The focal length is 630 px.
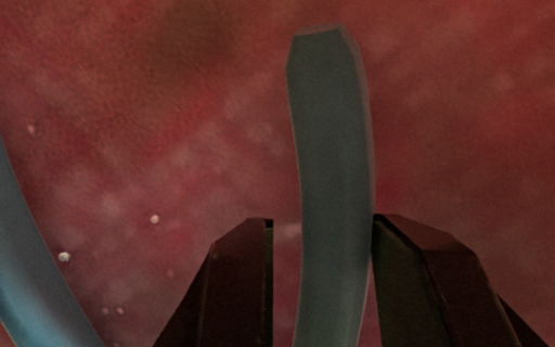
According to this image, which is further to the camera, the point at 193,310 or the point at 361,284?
the point at 361,284

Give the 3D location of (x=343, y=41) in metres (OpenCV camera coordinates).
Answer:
(0.010, -0.020, 0.095)

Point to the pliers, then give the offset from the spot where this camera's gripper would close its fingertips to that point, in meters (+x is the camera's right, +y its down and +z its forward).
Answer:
(336, 124), offset (0.000, -0.017, -0.015)

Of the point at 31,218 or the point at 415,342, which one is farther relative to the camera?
the point at 31,218

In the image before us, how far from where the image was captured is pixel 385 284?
9.7 centimetres

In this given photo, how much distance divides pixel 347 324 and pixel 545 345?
41 millimetres

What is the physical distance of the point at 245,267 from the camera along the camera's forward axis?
0.257 ft

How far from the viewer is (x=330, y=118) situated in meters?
0.096

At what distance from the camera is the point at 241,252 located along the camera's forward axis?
0.085 m

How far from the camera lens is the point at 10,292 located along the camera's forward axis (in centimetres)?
12.8

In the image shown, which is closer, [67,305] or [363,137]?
[363,137]

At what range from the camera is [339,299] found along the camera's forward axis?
10.8 cm

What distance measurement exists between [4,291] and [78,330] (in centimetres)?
1.9

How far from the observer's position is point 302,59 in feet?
0.311

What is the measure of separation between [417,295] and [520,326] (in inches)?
0.53

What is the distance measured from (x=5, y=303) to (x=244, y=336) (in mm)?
82

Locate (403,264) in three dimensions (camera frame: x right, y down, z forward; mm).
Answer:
(17, 12, 84)

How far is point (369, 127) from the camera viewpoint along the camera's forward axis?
10.2 centimetres
